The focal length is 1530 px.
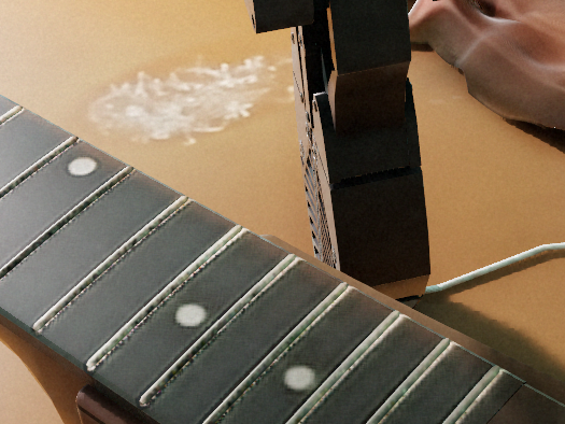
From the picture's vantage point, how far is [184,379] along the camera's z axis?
0.33 meters

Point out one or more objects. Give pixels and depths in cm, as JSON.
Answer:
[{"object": "reddish-brown cloth", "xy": [506, 32], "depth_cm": 53.5}]

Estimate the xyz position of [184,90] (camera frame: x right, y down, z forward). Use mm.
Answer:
(-35, -43, 543)

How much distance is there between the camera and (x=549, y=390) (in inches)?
12.63

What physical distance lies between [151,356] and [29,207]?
0.190ft

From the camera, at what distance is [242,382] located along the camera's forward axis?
0.32 metres

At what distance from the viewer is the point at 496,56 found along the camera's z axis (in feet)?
1.72

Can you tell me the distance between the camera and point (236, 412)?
31.8 cm

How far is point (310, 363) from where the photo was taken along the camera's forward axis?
32.5 centimetres

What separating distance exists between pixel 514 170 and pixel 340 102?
14.1cm

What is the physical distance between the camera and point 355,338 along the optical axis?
0.33 meters

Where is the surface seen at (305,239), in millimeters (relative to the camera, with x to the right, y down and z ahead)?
(7, 9, 485)

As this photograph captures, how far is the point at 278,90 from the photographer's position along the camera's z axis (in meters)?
0.54
